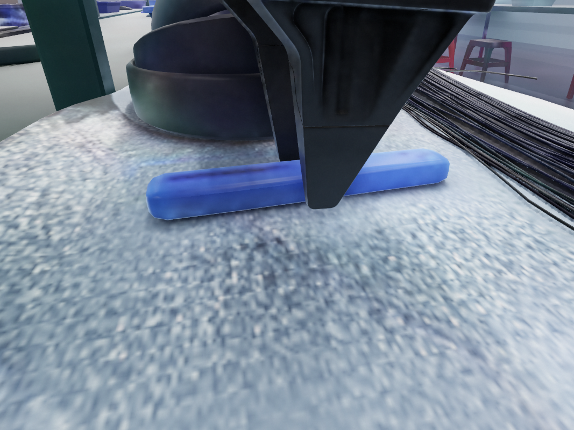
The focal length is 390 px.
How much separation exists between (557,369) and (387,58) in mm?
88

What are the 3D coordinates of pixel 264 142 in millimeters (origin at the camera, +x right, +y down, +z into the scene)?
(-13, -41, 223)

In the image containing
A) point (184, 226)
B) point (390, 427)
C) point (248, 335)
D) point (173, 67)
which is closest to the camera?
point (390, 427)

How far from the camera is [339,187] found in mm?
134

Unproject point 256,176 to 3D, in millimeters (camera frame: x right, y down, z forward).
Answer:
(-12, -15, 151)

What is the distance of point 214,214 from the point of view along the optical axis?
150 mm

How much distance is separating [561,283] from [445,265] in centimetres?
3.2

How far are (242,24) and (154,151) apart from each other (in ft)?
0.280

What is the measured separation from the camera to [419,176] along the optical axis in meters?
0.162

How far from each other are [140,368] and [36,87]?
0.470 m

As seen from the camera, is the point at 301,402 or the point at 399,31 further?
the point at 399,31

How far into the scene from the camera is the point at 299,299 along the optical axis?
0.349ft

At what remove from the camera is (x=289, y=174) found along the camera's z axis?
153 mm

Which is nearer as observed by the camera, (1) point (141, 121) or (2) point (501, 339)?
(2) point (501, 339)

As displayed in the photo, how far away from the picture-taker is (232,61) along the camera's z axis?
0.214 meters

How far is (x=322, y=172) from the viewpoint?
0.128m

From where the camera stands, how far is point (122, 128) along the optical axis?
0.822ft
